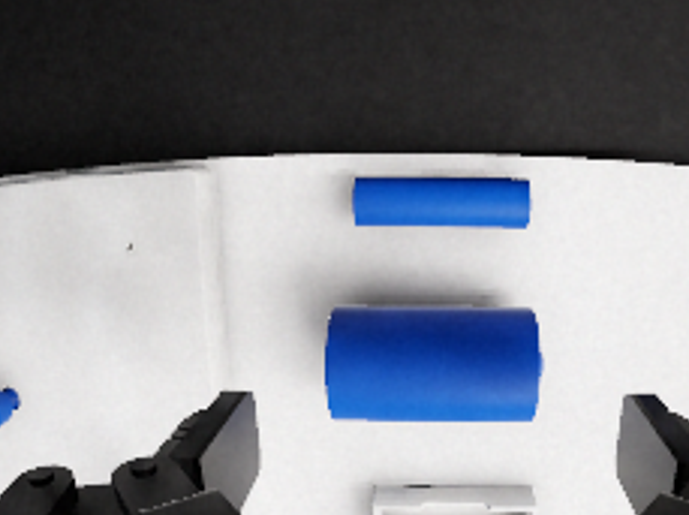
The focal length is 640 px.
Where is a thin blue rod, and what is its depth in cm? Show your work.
Pixel: (437, 194)
Edge pixels: (352, 199), (532, 204)
Apparent size = √((532 − 352)² + (204 − 199)²) = 180 px
Real size ≈ 5.0 cm
Depth = focal length × real size / apparent size = 640 × 5.0 / 180 = 17.8 cm
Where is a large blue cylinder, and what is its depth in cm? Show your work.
Pixel: (491, 387)
Edge pixels: (324, 364), (544, 364)
Apparent size = 544 − 324 = 220 px
Real size ≈ 5.8 cm
Depth = focal length × real size / apparent size = 640 × 5.8 / 220 = 16.9 cm
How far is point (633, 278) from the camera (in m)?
0.194
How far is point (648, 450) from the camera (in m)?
0.123
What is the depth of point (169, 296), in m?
0.185
